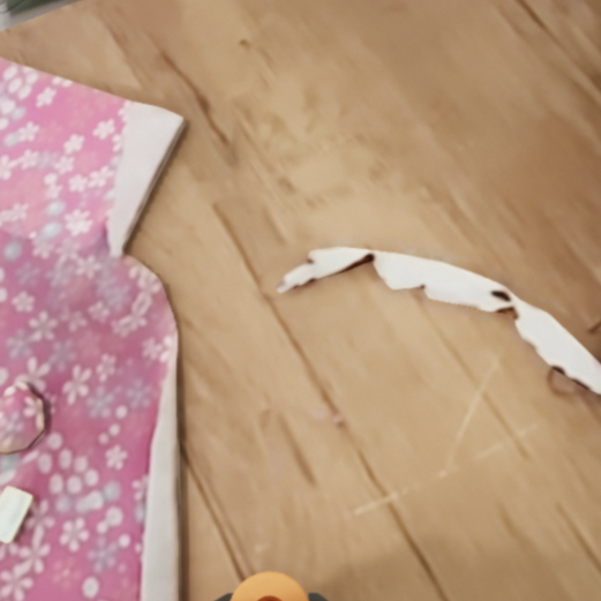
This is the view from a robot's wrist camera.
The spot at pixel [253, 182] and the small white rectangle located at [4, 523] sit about 153 millimeters from each other.
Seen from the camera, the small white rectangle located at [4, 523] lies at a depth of 232 millimeters.
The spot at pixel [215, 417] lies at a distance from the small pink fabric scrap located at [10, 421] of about 67 millimeters.
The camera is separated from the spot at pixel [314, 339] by 267 millimeters.
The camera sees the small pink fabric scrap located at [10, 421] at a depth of 245 millimeters.
